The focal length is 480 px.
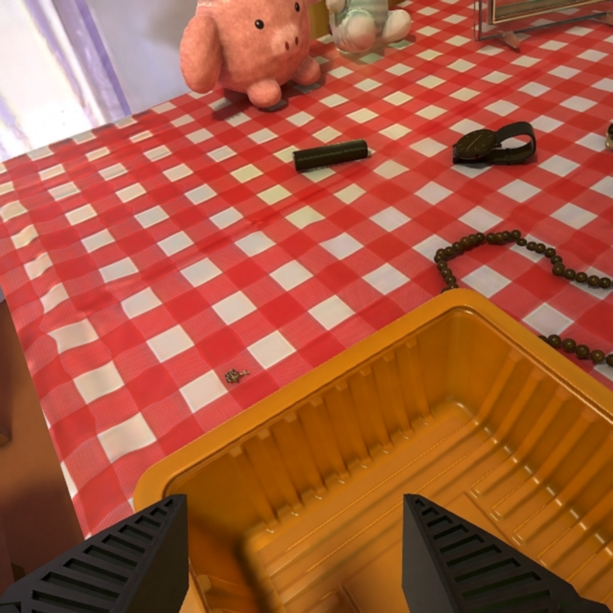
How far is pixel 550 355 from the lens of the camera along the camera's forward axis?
0.230 metres

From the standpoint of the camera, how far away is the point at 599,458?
214mm

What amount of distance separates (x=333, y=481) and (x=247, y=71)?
1.501 ft

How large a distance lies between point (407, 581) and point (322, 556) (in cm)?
12.4

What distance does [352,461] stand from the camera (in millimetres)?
266

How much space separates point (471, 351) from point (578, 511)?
92mm

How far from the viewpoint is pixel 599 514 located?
0.733ft

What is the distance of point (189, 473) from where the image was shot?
21.3 cm

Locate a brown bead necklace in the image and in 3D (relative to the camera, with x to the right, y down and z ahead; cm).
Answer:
(579, 278), at (19.0, -2.0, 33.3)

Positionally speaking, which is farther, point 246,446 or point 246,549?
point 246,549

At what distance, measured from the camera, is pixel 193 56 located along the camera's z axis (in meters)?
0.498

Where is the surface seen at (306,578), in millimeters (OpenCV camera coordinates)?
(0, 131, 231)

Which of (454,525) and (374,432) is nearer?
(454,525)

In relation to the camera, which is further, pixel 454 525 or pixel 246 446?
pixel 246 446

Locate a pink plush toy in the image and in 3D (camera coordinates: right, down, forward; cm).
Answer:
(245, 63), at (-6.7, -26.8, 52.8)

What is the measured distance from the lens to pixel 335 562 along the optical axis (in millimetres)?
233

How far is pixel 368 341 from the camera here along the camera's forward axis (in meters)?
0.247

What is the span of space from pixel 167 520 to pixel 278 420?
11.1cm

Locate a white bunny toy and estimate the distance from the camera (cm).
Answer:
(366,17), 58.3 cm

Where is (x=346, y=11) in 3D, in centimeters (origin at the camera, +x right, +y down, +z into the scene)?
(4.9, -36.6, 59.5)

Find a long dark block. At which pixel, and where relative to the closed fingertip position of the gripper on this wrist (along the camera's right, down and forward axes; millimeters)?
(353, 147), offset (50, -220, 334)
